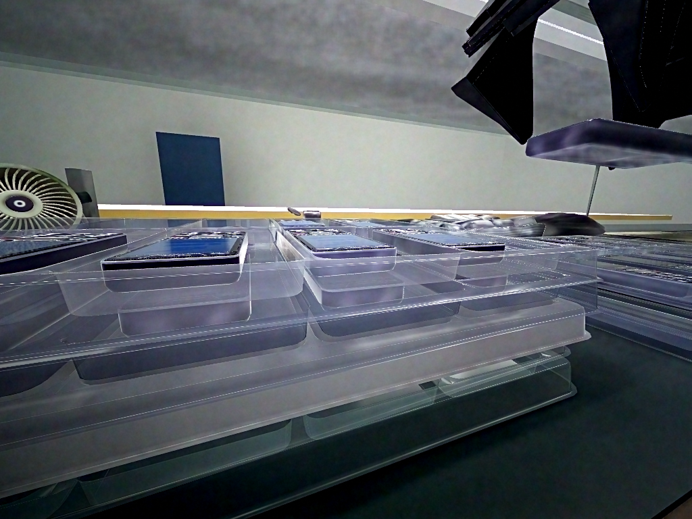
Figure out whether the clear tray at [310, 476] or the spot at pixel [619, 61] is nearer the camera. The clear tray at [310, 476]
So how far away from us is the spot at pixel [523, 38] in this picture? 7.9 inches
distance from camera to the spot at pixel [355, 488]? 4.1 inches
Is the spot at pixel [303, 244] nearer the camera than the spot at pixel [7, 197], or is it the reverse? The spot at pixel [303, 244]
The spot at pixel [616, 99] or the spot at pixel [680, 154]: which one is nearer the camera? The spot at pixel [680, 154]
